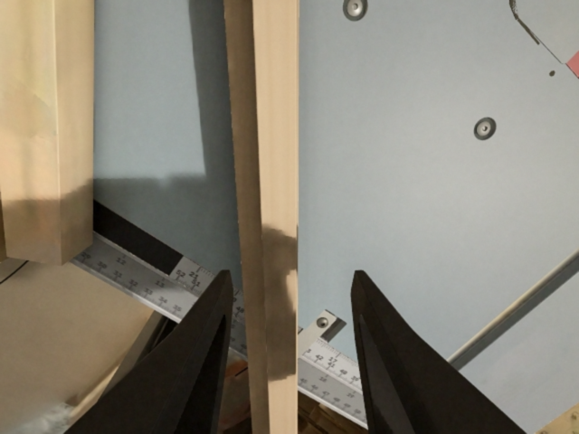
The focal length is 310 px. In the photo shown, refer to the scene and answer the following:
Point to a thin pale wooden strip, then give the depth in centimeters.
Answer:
[280,87], 9.4 centimeters

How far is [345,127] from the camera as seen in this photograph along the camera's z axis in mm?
144

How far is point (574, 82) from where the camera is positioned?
14.0cm

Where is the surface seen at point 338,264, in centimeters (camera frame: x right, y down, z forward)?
(2.7, 2.6, 16.9)

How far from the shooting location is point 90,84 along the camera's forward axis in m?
0.13

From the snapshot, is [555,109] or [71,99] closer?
[71,99]

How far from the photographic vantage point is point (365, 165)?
15.1 cm

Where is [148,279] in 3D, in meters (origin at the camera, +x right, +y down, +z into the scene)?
(-0.086, 0.038, 0.187)

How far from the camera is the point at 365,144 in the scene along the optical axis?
147 millimetres

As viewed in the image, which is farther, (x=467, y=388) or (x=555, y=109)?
(x=555, y=109)

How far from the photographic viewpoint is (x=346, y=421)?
1018mm

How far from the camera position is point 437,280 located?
17.4 centimetres

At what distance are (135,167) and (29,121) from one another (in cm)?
4.2

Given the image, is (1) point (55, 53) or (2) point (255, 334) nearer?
(1) point (55, 53)

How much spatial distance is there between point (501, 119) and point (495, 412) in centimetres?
13.6

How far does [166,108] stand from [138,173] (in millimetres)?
34

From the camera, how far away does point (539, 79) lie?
0.14 meters

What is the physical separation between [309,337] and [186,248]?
0.09m
